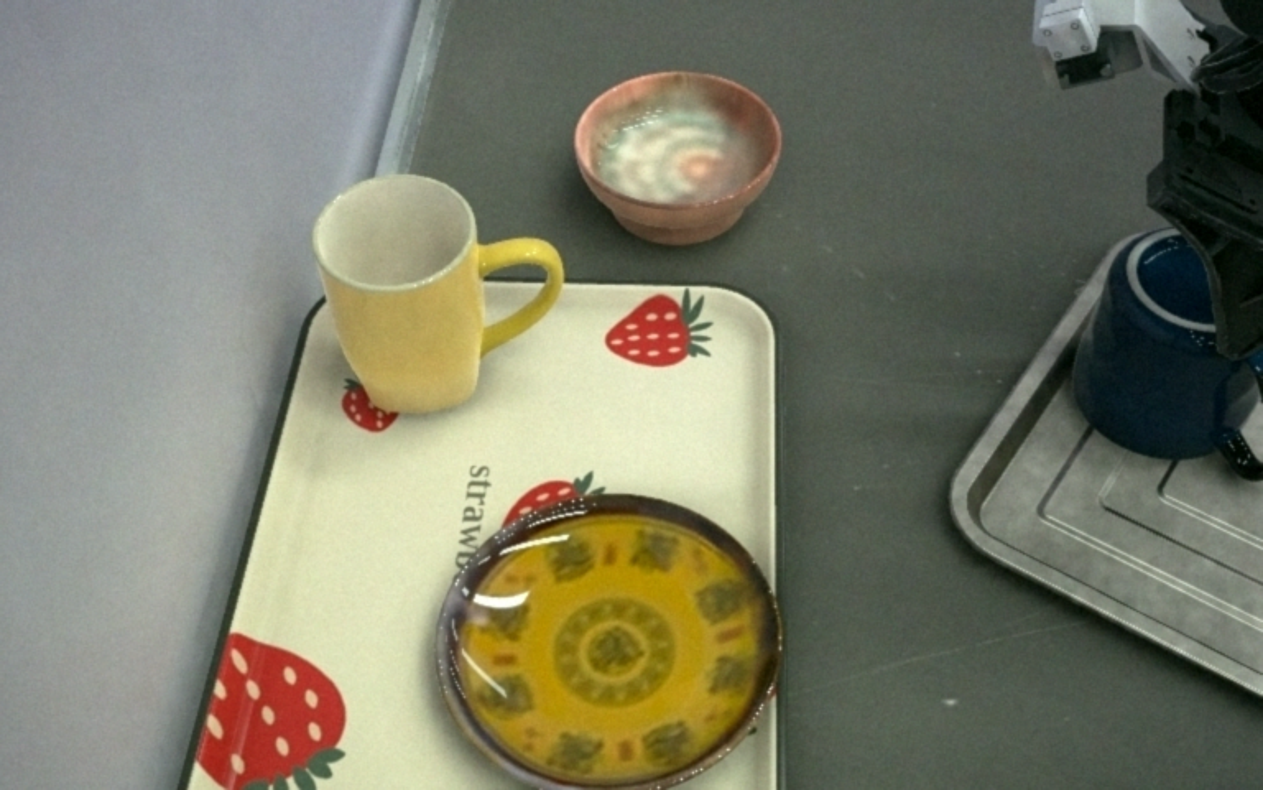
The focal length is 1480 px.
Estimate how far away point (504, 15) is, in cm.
100.2
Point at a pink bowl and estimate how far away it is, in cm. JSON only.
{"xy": [689, 158], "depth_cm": 87.2}
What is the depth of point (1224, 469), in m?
0.742
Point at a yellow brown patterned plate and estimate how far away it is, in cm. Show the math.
Position in the image: (591, 660)
Edge pixels: (434, 641), (782, 641)
Span in pixels = 782 - 434 = 348 px
True span ~ 15.6 cm
Depth = focal length * true span / span in pixels = 1480 * 15.6 / 348 = 66.3 cm
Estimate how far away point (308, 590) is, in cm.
70.9
